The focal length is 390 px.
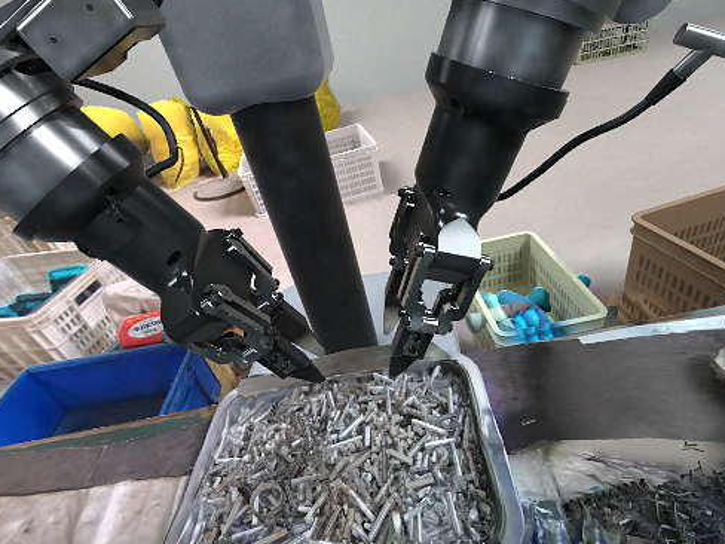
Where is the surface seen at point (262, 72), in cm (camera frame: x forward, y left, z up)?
(48.1, 12.5, 24.9)

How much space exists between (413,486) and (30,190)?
0.949 ft

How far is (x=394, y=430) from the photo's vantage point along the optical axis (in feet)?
1.04

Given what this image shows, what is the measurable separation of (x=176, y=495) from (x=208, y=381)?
522mm

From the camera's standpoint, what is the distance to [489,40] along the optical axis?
0.523 ft

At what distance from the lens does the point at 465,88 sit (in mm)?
167

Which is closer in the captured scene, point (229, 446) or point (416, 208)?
point (416, 208)

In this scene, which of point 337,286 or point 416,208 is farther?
point 337,286

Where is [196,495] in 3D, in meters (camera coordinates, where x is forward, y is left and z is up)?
(0.316, 0.135, -0.182)

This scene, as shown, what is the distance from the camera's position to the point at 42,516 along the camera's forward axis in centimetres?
35.6

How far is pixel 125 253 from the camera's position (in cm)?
20.0

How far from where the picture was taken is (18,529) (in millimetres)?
351

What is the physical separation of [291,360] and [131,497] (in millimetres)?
236

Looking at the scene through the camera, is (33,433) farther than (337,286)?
Yes

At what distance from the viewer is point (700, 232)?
90.1 centimetres

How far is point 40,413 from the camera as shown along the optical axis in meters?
0.85

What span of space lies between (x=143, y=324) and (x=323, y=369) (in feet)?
2.78
